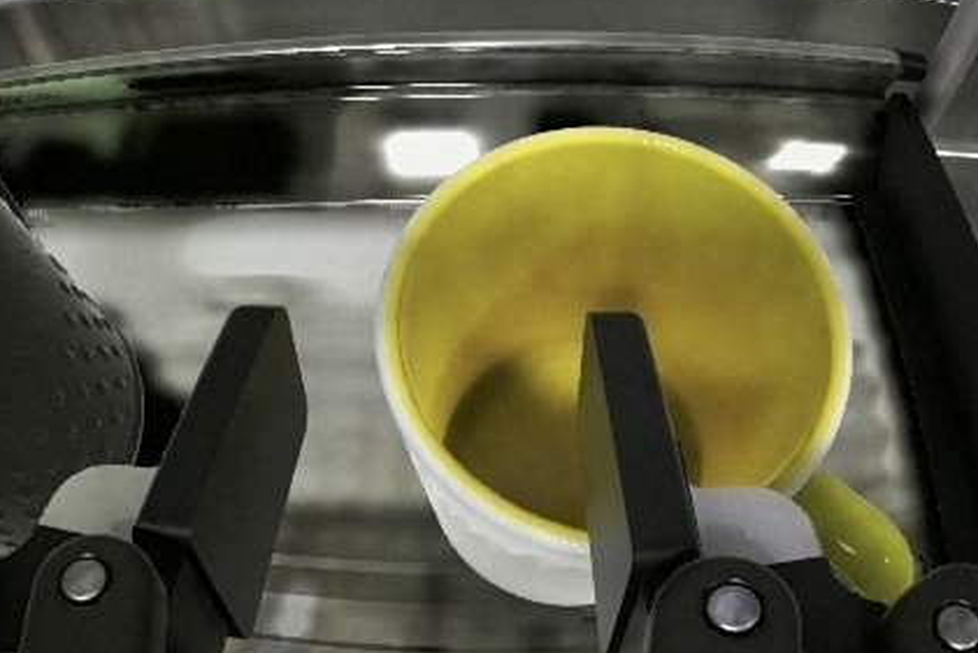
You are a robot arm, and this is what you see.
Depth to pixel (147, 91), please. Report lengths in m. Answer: About 0.240m
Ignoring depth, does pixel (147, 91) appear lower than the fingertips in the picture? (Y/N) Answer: N
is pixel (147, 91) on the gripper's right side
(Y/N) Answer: N
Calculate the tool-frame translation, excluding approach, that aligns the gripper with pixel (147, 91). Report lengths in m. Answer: Left: 0.129m, then down: 0.011m
